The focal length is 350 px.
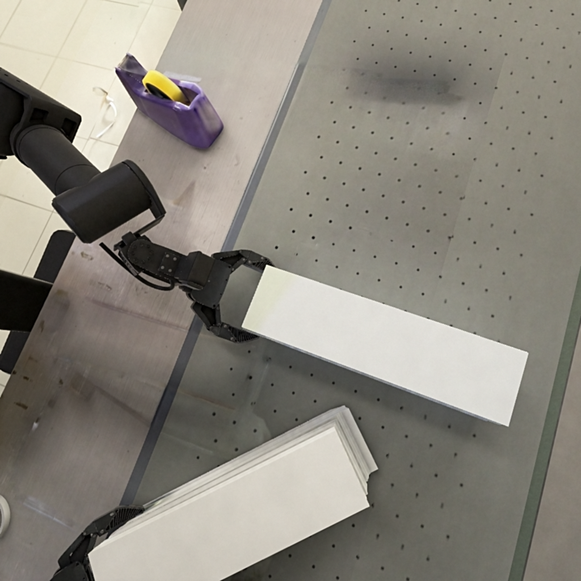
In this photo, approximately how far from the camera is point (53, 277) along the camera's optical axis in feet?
4.323

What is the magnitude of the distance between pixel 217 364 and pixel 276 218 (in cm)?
29.9

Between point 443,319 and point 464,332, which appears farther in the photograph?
point 443,319

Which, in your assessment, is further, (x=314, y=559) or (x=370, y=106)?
(x=370, y=106)

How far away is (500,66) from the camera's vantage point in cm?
70.1

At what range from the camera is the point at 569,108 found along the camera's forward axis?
66.8 cm

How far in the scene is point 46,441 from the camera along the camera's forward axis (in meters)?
0.653

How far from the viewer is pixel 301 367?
2.054ft

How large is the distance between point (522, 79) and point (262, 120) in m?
0.520

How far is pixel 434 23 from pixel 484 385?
736 mm

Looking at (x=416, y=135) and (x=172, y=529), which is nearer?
(x=172, y=529)

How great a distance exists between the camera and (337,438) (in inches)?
18.94

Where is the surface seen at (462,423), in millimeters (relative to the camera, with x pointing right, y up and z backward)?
(283, -220, -581)

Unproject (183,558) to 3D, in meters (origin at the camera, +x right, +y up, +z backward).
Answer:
(-0.144, -0.360, -0.473)

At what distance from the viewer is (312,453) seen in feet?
1.577

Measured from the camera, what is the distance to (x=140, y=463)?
0.626 m

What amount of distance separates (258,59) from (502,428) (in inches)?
33.91
